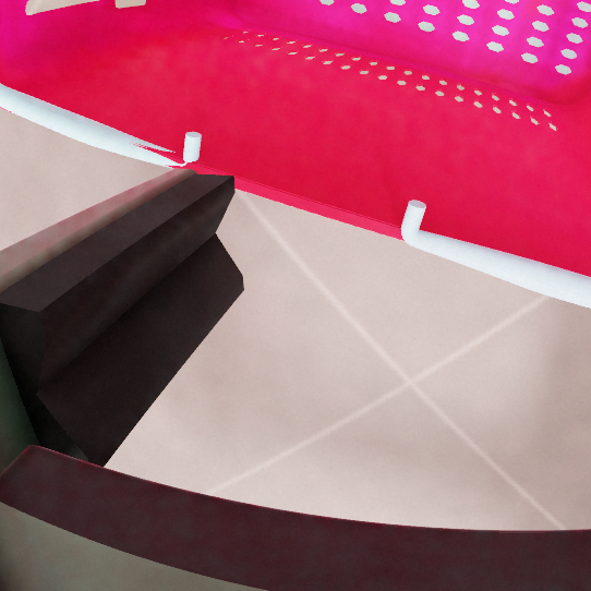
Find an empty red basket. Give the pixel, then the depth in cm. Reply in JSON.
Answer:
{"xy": [101, 84], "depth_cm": 25.5}

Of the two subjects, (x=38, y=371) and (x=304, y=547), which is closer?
(x=304, y=547)

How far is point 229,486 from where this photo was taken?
76.8cm

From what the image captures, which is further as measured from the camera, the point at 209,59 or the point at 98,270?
the point at 209,59

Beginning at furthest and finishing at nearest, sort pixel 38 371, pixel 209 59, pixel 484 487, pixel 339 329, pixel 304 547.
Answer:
pixel 484 487, pixel 339 329, pixel 209 59, pixel 38 371, pixel 304 547

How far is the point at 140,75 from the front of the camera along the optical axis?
268 mm

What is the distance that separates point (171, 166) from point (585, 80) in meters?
0.280

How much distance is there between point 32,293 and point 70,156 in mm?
623

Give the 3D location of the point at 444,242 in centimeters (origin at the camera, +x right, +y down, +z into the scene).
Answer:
(5.3, -1.9, 19.3)

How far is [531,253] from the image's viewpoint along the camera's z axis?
19.8cm

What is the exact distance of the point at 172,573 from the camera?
0.080 feet

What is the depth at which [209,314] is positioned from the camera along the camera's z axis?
0.290 ft

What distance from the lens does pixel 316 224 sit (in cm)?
54.7

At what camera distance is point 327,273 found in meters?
0.568

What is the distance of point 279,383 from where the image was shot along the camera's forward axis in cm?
65.2

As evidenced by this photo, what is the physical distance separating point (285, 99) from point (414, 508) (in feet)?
1.928

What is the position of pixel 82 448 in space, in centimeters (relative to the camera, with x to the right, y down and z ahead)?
(-2.4, 1.8, 5.9)

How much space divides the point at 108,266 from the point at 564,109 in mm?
352
